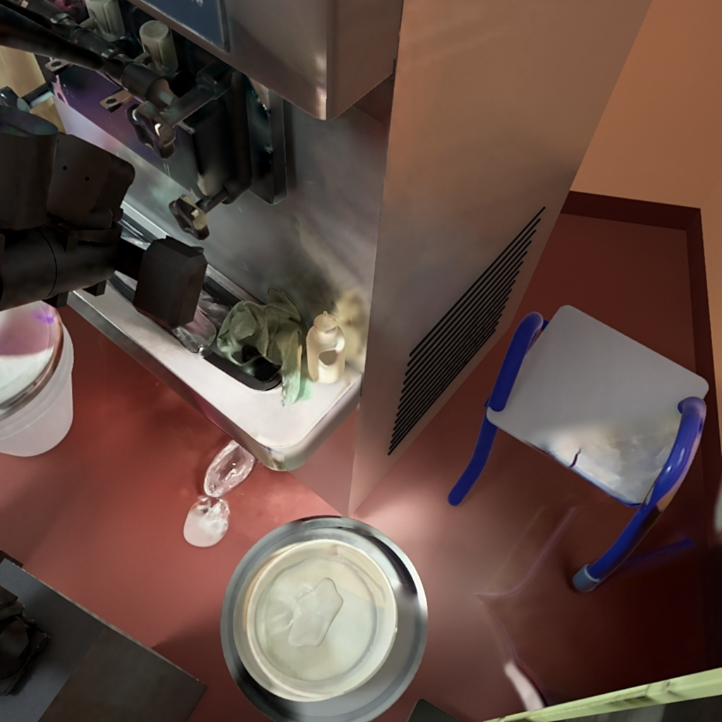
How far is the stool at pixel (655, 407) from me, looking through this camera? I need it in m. 1.30
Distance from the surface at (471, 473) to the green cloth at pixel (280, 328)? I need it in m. 0.71
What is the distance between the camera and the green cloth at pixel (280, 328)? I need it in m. 0.89
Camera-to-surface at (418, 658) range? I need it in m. 1.04
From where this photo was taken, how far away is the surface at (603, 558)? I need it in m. 1.40
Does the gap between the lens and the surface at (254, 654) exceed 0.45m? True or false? true
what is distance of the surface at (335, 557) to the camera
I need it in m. 1.01
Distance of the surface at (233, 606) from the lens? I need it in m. 1.08
